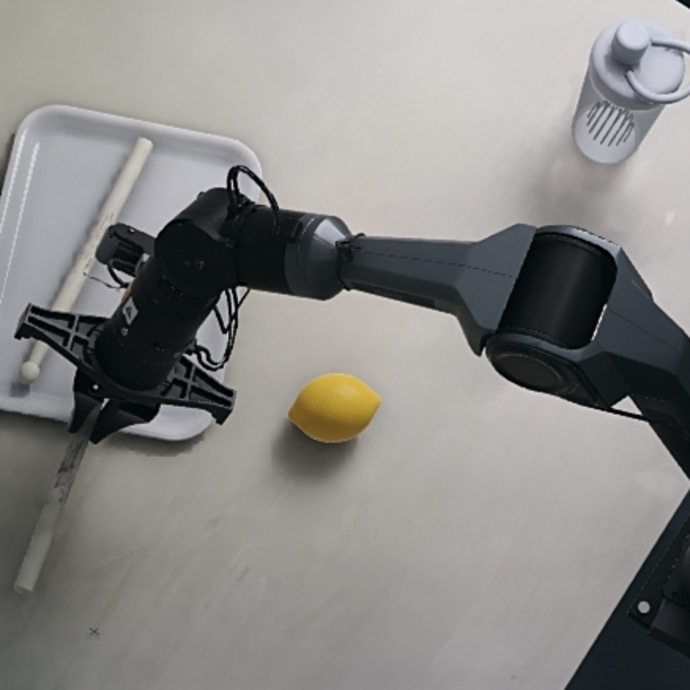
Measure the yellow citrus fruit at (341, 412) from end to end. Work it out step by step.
Physical size ~ 5.6 cm
Endpoints: (303, 387), (365, 428)
Size in the image = sqrt((365 - 303)**2 + (428 - 387)**2) = 74 px
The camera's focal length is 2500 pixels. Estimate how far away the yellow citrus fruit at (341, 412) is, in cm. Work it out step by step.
Depth = focal length * physical size / size in the image = 2500 * 5.6 / 74 = 189.2 cm
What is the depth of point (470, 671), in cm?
187.7
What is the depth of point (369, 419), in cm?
190.7
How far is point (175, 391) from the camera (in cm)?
180.0
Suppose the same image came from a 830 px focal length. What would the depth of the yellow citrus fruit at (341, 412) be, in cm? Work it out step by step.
Depth = focal length * physical size / size in the image = 830 * 5.6 / 74 = 62.8 cm
